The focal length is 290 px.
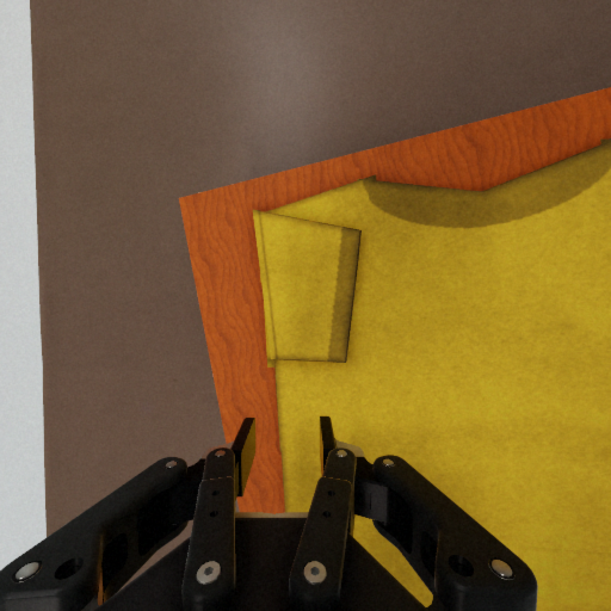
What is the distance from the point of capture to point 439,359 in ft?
0.702

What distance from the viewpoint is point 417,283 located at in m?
0.213

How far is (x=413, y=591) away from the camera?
22.7 cm

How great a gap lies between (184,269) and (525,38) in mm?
434

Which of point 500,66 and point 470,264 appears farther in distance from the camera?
point 500,66

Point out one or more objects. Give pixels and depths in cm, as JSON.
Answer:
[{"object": "orange wooden platform", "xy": [233, 326], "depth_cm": 24.2}]

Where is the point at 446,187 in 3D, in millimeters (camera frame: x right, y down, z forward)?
(100, -83, 208)

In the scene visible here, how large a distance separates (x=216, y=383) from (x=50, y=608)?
178 mm

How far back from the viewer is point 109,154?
0.370 meters

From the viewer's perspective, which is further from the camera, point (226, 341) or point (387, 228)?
point (226, 341)

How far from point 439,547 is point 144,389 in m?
0.390

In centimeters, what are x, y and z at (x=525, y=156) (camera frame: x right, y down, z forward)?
(15.0, -10.2, 20.2)

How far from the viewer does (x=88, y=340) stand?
0.388 m

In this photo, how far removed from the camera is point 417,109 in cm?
31.1

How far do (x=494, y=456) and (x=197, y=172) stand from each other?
0.403 m

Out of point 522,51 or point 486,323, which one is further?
point 522,51

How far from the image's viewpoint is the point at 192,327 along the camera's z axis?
14.43 inches

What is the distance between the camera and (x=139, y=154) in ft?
1.193
